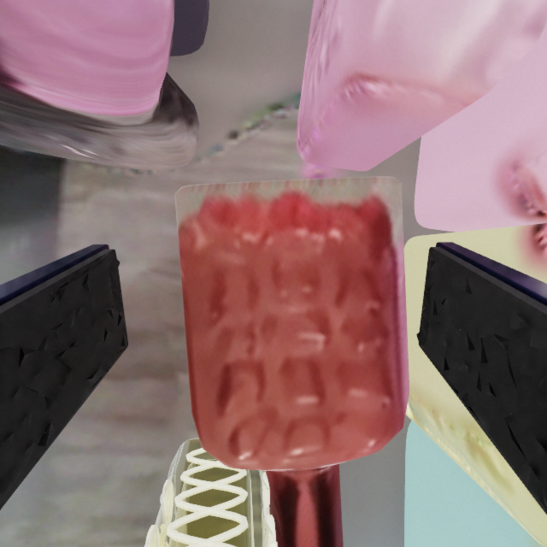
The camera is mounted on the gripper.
What's the depth of point x=266, y=375 in this frame?
Answer: 9.5 centimetres
What's the depth of point x=530, y=396 in this frame?
Answer: 5.2 centimetres
What's the depth of the red perfume bottle at x=271, y=336 in this frame?
Answer: 9.5 centimetres
What's the depth of point x=239, y=446 in this frame?
Answer: 9.6 centimetres
What's the depth of point x=187, y=16 in this frame?
Answer: 9.8 centimetres
What's the depth of point x=455, y=325 in this frame?
Answer: 7.4 centimetres
Find the real distance, not the image one, between the red perfume bottle at x=271, y=336 and point x=349, y=113.
Answer: 5.4 centimetres
Depth reading at point x=349, y=113?
Answer: 7.6 centimetres
